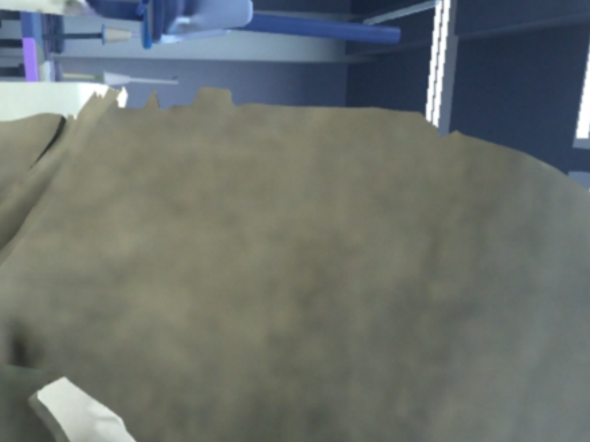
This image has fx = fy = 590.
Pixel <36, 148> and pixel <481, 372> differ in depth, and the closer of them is pixel <481, 372>.
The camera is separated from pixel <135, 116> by 181 millimeters.
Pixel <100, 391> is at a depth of 152 millimeters.
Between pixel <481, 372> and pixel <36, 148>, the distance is 250 millimeters.
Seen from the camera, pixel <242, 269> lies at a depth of 141 millimeters.
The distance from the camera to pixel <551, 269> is 111 millimeters.
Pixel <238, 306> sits 139 millimeters from the camera.
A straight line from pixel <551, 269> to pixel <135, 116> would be 125 millimeters long.
